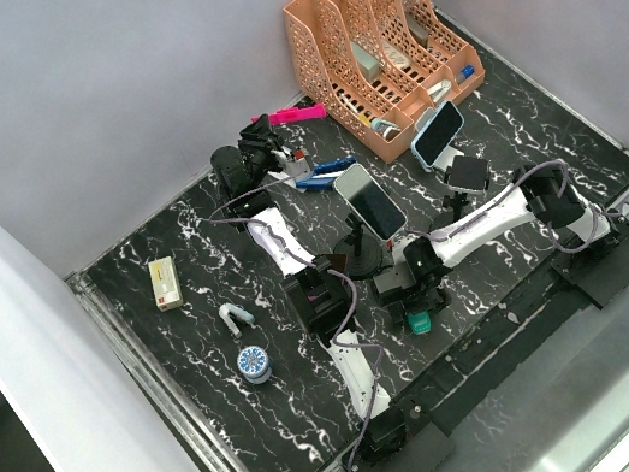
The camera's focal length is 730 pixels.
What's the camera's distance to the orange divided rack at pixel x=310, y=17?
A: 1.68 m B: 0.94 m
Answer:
A: 1.68 m
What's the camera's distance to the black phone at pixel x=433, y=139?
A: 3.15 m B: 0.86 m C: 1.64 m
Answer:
C: 1.64 m
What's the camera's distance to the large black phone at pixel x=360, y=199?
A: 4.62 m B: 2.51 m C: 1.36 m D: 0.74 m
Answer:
C: 1.36 m
